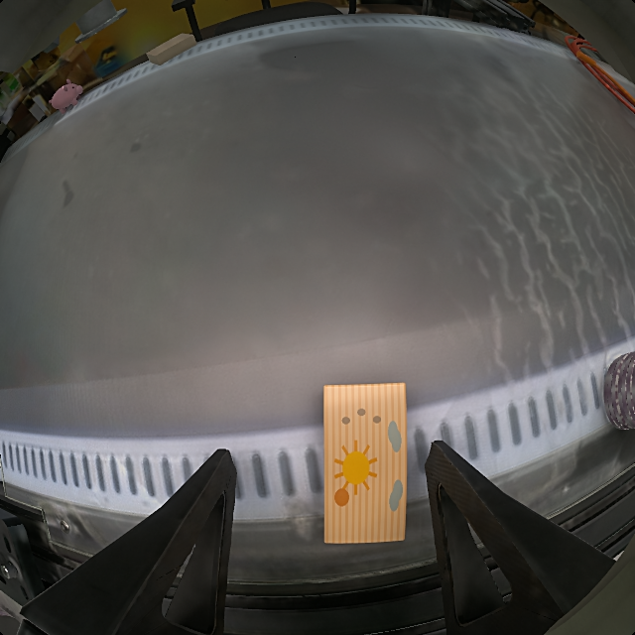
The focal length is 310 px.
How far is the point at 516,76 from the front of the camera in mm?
176

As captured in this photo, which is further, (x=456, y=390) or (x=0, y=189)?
(x=0, y=189)

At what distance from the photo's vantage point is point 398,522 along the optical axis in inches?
3.44

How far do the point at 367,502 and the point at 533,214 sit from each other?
0.164 m

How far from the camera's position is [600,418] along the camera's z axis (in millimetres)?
102

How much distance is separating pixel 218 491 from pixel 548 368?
0.143m

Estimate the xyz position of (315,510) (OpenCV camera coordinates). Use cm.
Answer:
(-0.1, 7.7, 10.7)

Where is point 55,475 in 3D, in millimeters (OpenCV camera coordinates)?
(-151, 91, 115)

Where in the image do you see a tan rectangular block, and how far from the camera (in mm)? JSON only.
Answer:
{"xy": [166, 49], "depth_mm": 206}

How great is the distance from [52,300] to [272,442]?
0.546ft

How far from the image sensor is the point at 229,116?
17.3cm

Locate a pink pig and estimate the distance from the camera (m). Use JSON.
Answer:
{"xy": [65, 94], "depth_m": 0.204}

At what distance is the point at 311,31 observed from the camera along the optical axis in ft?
0.687

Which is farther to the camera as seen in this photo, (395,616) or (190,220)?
(190,220)

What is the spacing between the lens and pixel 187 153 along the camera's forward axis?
0.543 ft

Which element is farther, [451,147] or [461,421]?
[451,147]

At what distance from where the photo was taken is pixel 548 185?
140mm

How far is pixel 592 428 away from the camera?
0.334ft

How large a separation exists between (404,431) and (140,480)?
0.120 m
